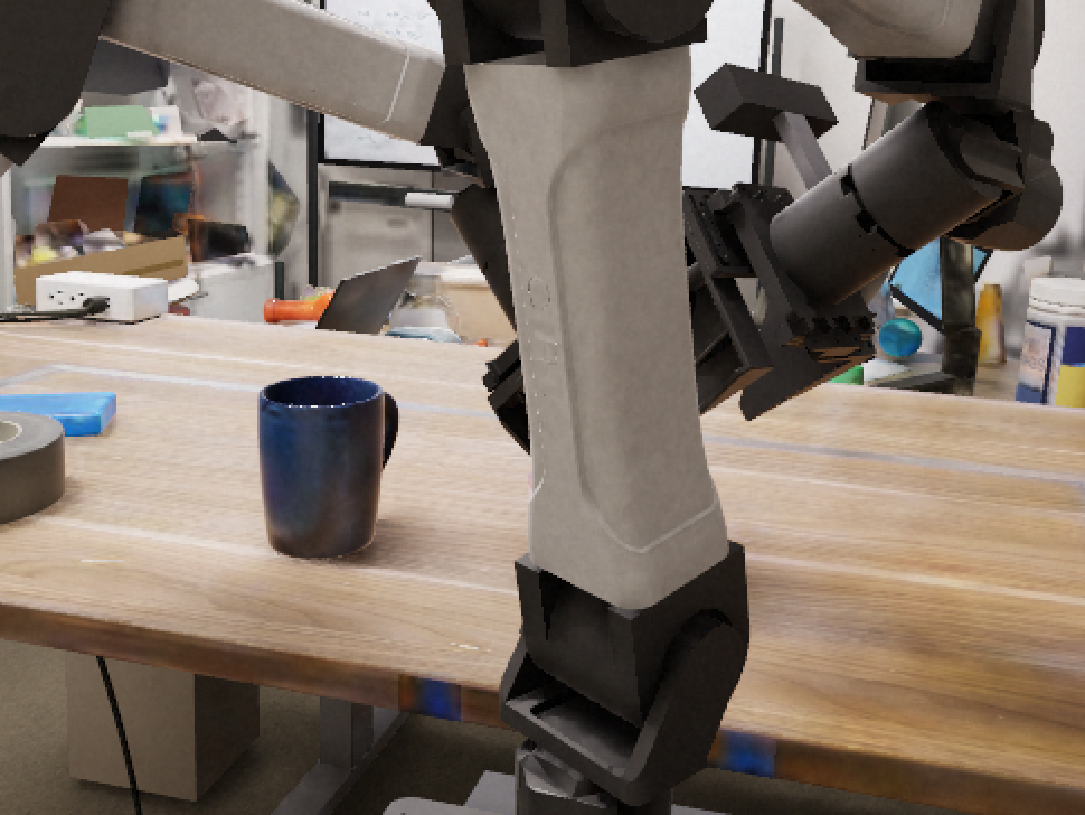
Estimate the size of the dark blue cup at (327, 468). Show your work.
Physical span ≈ 12.9 cm
Edge pixels: (327, 376), (327, 559)
Span in pixels = 559 - 376 = 183 px
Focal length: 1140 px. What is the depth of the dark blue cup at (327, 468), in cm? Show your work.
Depth = focal length × physical span / span in pixels = 1140 × 12.9 / 183 = 80.4 cm
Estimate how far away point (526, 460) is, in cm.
97.7
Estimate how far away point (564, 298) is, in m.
0.39
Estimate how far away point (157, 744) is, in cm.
186.3
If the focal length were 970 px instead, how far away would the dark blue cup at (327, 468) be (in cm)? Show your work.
Depth = focal length × physical span / span in pixels = 970 × 12.9 / 183 = 68.4 cm
